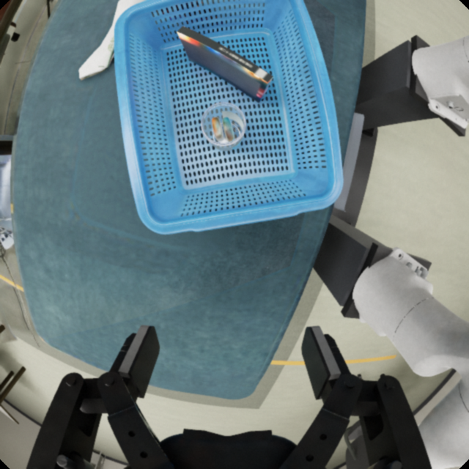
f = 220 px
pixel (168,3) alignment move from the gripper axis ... 89 millimetres left and 340 millimetres up
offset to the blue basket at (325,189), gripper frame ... 121 millimetres right, 64 millimetres up and 178 millimetres forward
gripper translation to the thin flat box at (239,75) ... 10 millimetres right, 218 millimetres up and 202 millimetres forward
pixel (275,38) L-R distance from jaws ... 70 millimetres right
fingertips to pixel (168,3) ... 391 millimetres
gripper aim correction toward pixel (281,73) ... 79 millimetres right and 248 millimetres up
